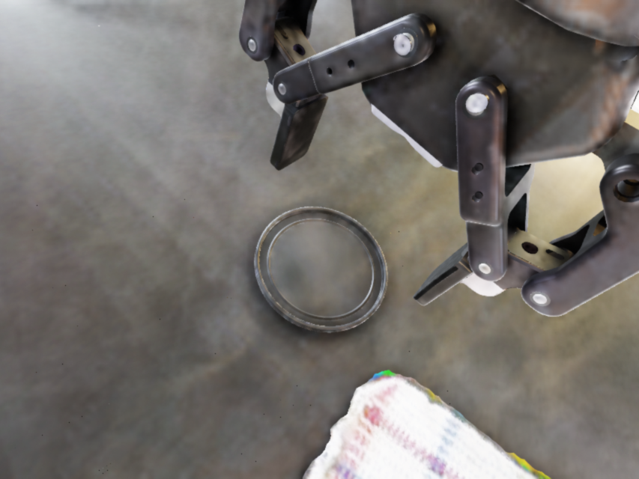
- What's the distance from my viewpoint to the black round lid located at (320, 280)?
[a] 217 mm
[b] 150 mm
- a
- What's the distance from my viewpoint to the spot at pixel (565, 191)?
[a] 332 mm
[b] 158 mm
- a
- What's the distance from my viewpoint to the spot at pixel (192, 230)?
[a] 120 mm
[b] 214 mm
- b
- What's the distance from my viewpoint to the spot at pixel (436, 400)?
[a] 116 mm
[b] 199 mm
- b
